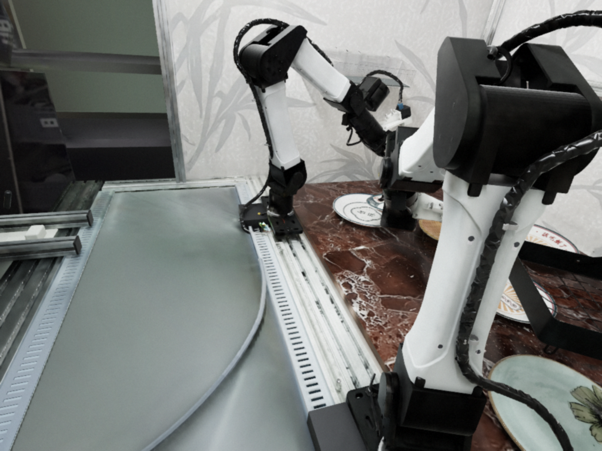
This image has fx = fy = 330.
The depth gap between the point at column 547, row 107 and the farther point at column 170, row 317 is 36.8 centimeters.
From where the picture was taken, the black dish rack at column 541, row 256 is about 75.4 centimeters away.
Checking the point at column 503, row 117 against the point at column 397, row 155, the farther from the camera turns out to be the point at column 397, row 155.
The 3D distance between the black dish rack at column 541, row 256 and the point at column 170, row 317 comes to 80.5 centimeters.
The point at column 331, row 361 appears at a camera distance of 52.4 centimeters.
From the lens, the point at column 398, row 195 is about 53.3 centimeters away.
